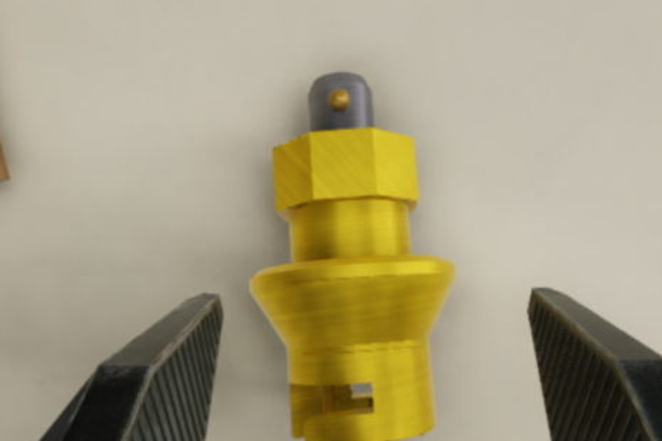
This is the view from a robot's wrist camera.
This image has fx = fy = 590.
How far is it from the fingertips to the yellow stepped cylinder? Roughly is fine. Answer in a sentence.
The Euclidean distance from the gripper fingertips to the yellow stepped cylinder is 1 cm.

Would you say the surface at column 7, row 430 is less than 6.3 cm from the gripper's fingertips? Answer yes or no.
no

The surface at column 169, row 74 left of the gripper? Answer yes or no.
yes

